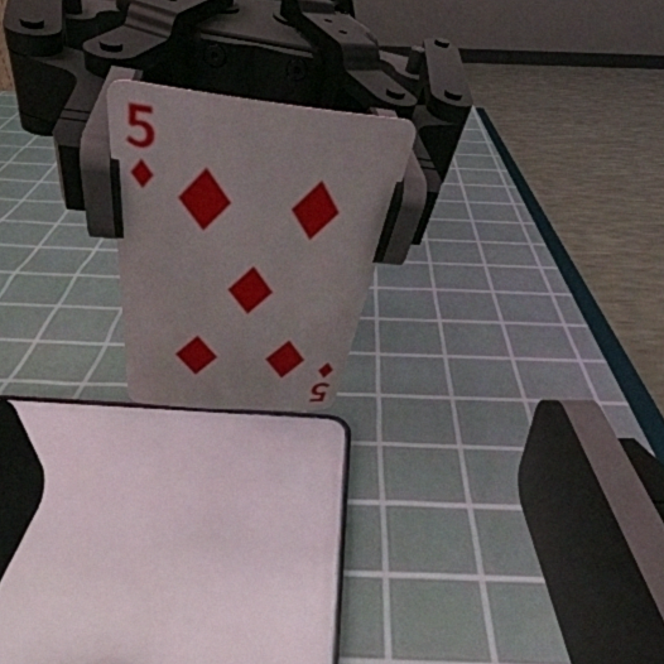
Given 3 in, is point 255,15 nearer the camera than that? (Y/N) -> N
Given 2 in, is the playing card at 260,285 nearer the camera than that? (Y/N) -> N
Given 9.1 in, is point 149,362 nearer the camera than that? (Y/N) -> Y
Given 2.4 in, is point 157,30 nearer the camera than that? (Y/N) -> N
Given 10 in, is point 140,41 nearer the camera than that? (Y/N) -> Y
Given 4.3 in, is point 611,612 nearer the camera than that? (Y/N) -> Y
